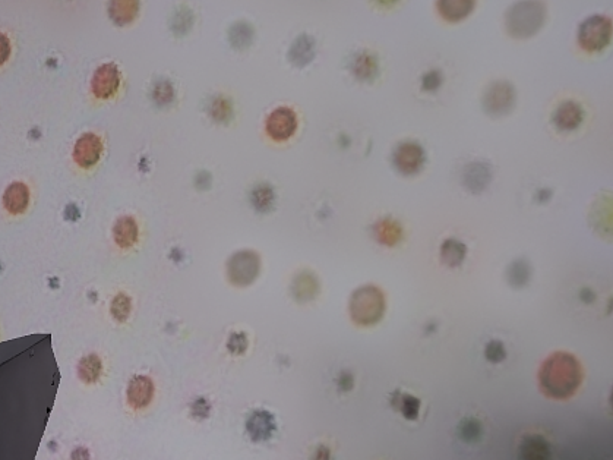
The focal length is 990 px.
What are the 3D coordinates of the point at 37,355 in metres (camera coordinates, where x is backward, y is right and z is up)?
(-0.077, -0.021, -0.010)

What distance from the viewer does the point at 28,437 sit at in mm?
74

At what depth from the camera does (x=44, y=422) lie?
8.0cm

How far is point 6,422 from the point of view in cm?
6.8

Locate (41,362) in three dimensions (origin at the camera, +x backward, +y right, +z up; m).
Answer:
(-0.079, -0.021, -0.011)

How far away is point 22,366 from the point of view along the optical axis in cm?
7.3

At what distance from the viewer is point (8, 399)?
69 millimetres

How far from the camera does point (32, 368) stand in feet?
0.249

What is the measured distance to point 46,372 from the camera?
80 millimetres

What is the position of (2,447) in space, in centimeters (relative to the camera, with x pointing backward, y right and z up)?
(-6.7, -2.1, -1.5)

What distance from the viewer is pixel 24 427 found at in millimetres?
73

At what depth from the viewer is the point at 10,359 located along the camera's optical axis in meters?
0.070
